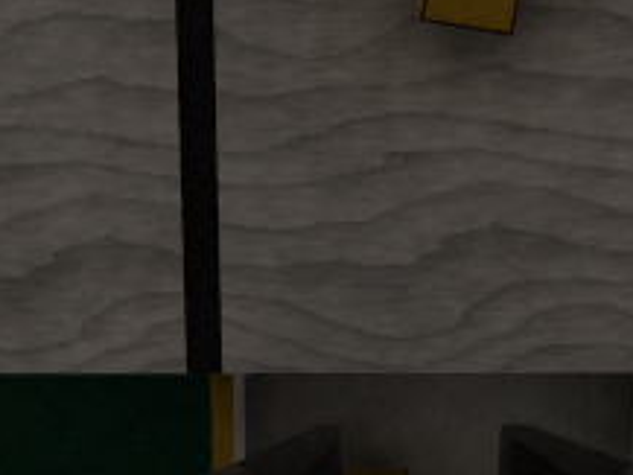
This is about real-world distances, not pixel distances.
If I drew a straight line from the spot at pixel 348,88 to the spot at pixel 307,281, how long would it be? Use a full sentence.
The distance from the spot at pixel 348,88 to the spot at pixel 307,281 is 1.3 in.
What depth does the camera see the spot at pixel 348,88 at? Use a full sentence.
The depth of the spot at pixel 348,88 is 8.8 in.
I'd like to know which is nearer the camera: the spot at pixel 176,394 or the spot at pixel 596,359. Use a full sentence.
Measured from the camera, the closer of the spot at pixel 176,394 and the spot at pixel 596,359 is the spot at pixel 596,359.
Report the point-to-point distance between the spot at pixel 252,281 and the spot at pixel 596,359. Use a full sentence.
The distance of the spot at pixel 252,281 from the spot at pixel 596,359 is about 2.3 in.
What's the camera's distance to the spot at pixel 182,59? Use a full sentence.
The spot at pixel 182,59 lies at roughly 8.8 in from the camera.
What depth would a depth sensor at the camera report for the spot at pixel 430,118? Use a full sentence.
From the lens, the spot at pixel 430,118 is about 8.8 in away.
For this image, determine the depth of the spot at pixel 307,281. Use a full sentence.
Measured from the camera, the spot at pixel 307,281 is 9.0 in away.
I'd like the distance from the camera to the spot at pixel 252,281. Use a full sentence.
The spot at pixel 252,281 sits 9.1 in from the camera.
